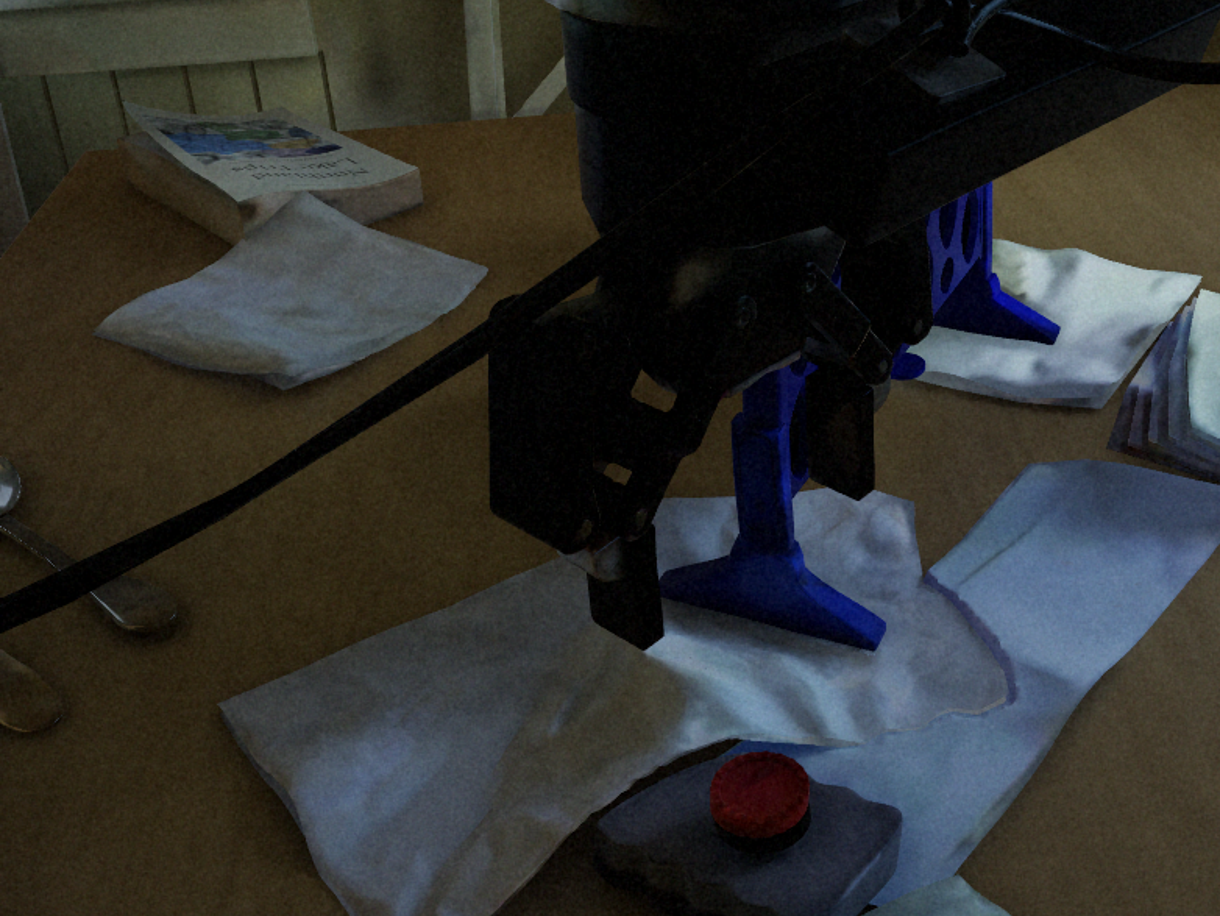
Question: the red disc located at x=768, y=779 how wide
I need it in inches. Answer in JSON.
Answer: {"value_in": 1.2}

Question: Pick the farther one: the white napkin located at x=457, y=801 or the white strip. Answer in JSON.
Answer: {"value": "white strip"}

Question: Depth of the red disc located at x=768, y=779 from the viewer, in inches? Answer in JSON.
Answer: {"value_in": 19.2}

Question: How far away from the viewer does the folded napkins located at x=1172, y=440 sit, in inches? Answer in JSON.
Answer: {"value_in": 28.0}

